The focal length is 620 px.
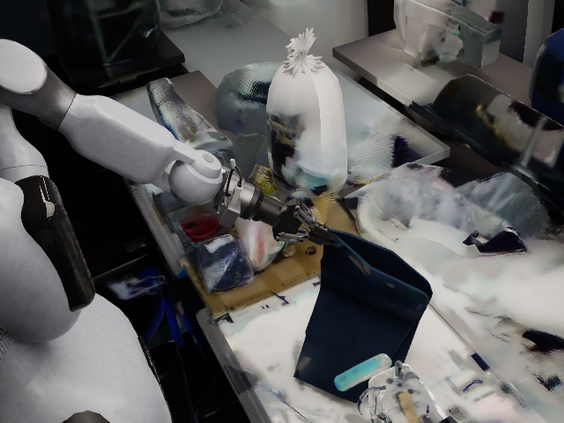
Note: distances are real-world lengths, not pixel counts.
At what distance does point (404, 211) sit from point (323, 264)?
605 millimetres

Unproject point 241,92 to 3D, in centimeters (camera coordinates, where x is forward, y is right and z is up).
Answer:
(214.4, -14.1, 41.1)

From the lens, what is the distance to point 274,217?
1.152 meters

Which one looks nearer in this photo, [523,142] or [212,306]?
[212,306]

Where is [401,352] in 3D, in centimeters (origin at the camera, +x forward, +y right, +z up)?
(128.1, 24.6, -28.9)

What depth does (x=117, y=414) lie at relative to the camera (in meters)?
0.722

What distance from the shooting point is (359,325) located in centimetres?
129.7

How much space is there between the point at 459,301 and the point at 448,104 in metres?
0.851

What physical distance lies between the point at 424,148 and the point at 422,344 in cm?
92.1

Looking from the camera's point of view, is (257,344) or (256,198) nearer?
(256,198)

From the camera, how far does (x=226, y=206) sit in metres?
1.081

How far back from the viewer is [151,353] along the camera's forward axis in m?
1.660

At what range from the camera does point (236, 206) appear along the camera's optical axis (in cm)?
108.2

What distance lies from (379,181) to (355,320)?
65.3 centimetres

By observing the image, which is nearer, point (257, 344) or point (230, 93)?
point (257, 344)

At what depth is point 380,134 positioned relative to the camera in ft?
7.285

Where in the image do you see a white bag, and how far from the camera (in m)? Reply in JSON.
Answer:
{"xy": [305, 161], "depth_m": 1.756}

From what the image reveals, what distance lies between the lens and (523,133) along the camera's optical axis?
1.818 metres
